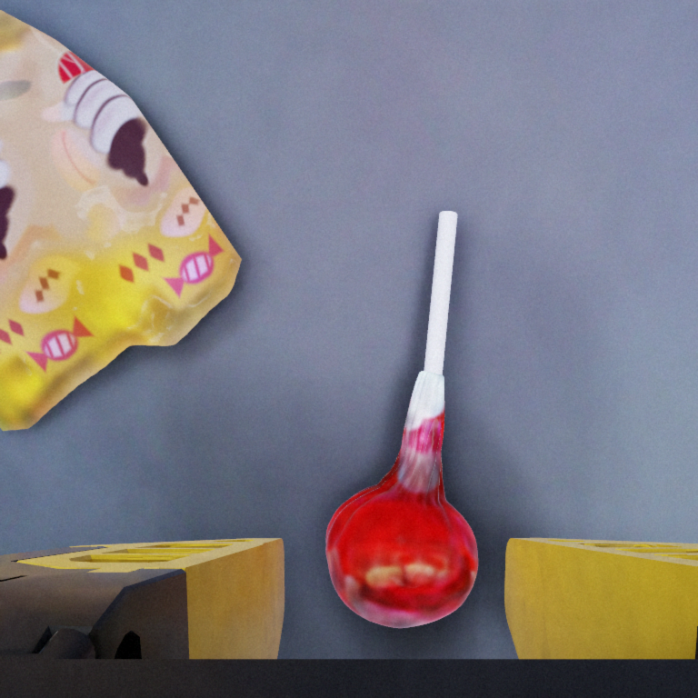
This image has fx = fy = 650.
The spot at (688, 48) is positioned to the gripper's right.
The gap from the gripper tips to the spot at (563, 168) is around 3.3in.
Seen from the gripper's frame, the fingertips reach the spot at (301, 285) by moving 0.7in left, 2.0in up and 0.8in forward.
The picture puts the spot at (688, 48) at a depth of 4.9in.
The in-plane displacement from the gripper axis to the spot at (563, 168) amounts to 1.3in right and 2.9in up.
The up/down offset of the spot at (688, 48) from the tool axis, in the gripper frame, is 3.8in up.
